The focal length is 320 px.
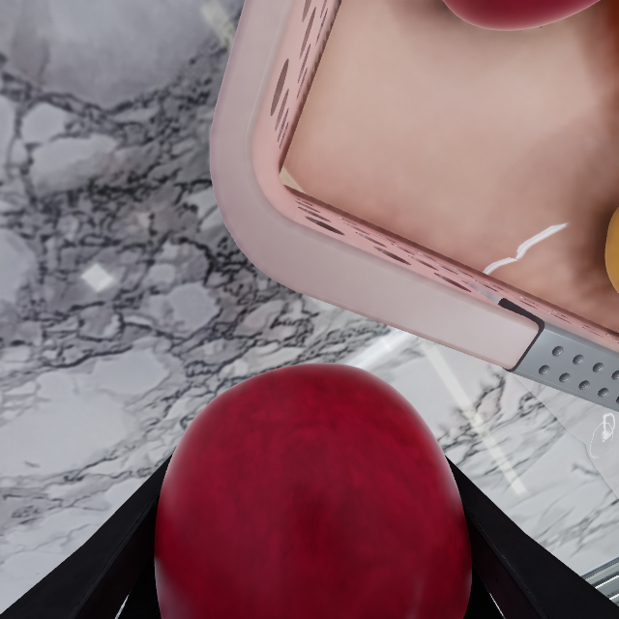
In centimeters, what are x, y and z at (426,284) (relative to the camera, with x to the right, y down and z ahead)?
(2.0, -0.4, 5.5)

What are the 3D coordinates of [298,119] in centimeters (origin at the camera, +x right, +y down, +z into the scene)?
(-0.4, -6.9, 11.7)

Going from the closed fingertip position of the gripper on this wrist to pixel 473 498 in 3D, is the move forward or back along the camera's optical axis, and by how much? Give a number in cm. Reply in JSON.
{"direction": "back", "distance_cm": 2.7}

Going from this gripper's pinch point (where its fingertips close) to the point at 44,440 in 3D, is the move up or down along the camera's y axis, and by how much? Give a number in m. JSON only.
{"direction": "down", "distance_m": 0.019}

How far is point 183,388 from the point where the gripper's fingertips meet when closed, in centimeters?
8.5

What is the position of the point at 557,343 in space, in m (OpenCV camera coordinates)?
(0.048, 0.007, 0.062)

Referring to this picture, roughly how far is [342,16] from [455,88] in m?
0.046

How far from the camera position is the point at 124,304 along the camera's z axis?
13.9 cm

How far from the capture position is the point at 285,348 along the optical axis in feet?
0.509

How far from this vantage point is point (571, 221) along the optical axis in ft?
0.443

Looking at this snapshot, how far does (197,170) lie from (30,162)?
0.058m

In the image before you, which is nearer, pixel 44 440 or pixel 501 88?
pixel 501 88

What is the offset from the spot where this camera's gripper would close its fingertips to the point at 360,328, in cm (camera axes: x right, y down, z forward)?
(2.5, -3.7, 5.7)

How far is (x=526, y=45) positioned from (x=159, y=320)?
0.576ft

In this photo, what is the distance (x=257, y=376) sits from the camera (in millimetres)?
78

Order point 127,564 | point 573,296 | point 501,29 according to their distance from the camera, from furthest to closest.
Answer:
point 573,296, point 501,29, point 127,564

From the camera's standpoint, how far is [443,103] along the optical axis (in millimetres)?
117

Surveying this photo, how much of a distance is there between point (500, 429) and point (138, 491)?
19.5 centimetres

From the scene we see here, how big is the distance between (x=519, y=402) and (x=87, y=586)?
0.677 ft

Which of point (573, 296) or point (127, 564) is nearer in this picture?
point (127, 564)

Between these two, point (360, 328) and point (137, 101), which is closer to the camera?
point (137, 101)

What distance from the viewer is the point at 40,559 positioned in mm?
187

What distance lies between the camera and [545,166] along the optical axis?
0.414 feet

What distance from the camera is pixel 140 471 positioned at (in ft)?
0.565

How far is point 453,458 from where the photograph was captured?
0.196 metres

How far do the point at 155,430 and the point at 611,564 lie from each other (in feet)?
1.236

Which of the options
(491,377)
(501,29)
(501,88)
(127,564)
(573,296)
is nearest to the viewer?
(127,564)
